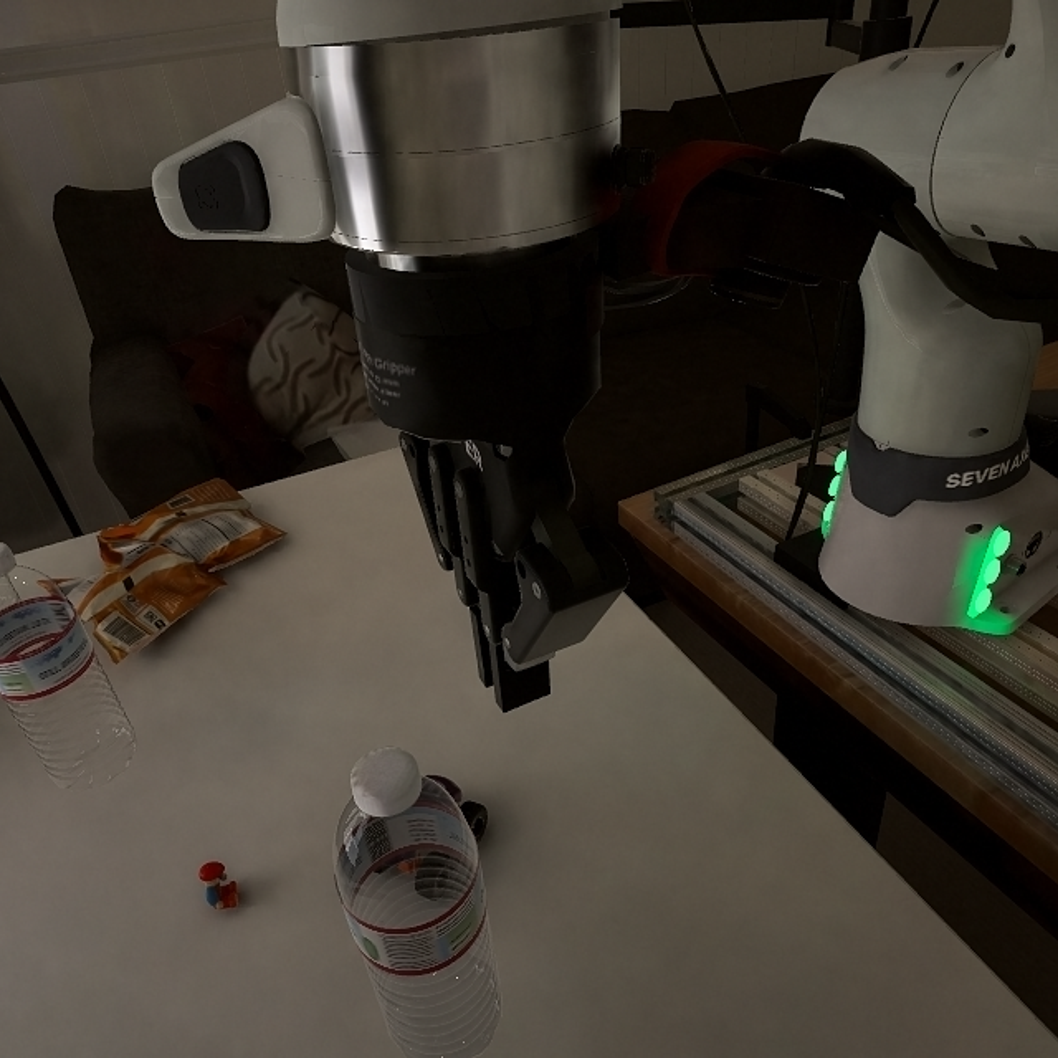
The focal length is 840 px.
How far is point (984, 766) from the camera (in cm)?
58.7
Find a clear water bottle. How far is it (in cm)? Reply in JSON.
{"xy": [422, 862], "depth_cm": 33.8}
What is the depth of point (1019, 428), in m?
0.59
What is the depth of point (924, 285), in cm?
56.2
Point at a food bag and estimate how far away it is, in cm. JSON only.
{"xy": [126, 624], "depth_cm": 71.0}
